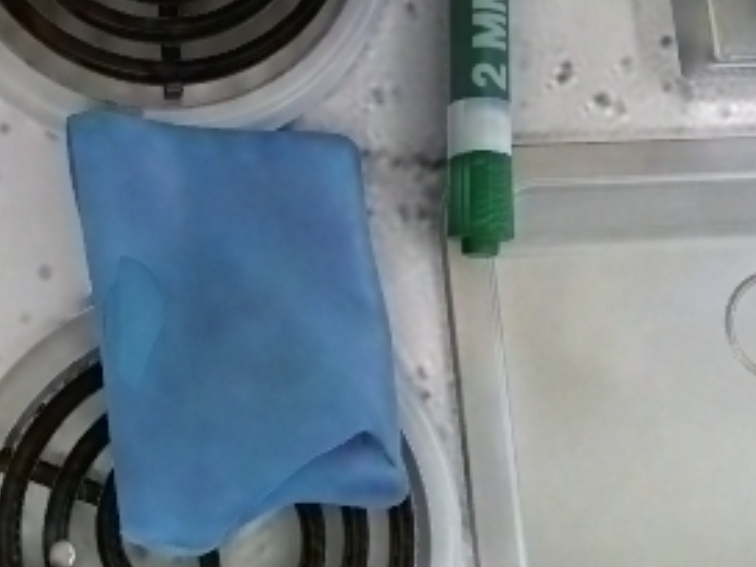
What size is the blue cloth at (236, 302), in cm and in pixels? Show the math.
Actual size ≈ 9.6 cm
Opposite edges: (212, 128), (267, 511)
Size in pixels = √((267 - 212)² + (511 - 128)²) = 387 px
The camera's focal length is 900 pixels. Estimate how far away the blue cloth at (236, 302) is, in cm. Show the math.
Depth = focal length × actual size / size in pixels = 900 × 9.6 / 387 = 22.3 cm
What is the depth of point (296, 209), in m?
0.234
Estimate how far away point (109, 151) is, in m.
0.216
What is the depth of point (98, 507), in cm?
21.5
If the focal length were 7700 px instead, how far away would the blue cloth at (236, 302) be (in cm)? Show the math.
Depth = focal length × actual size / size in pixels = 7700 × 9.6 / 387 = 191.0 cm
